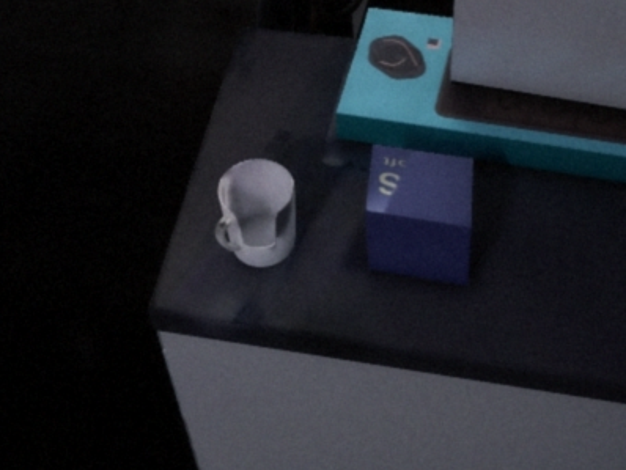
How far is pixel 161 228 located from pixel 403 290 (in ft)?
2.734

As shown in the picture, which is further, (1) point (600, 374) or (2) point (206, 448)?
(2) point (206, 448)

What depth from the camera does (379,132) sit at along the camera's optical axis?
1.285 m

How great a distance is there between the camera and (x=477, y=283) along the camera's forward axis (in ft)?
3.922

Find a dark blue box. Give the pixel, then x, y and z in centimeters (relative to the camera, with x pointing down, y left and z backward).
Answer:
(414, 230), at (-0.4, -9.3, -114.3)

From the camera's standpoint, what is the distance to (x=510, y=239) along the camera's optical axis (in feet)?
4.015

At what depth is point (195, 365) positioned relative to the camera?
4.192 ft

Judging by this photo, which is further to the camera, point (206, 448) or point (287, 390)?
point (206, 448)

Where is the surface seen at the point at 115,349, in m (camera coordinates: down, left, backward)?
(0.170, 0.291, -1.833)

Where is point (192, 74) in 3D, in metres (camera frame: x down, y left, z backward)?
(-0.277, 0.208, -2.152)

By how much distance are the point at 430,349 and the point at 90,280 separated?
2.883 ft

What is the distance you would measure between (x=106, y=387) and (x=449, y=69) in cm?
76.9

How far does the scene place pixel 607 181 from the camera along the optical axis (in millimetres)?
1259

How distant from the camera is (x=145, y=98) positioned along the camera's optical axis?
2126 millimetres

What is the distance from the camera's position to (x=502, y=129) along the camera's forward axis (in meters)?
1.251

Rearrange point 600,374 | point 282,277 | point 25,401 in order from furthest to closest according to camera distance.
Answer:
point 25,401 → point 282,277 → point 600,374

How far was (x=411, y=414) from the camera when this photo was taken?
1.265m

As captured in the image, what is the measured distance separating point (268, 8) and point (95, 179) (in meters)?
0.573
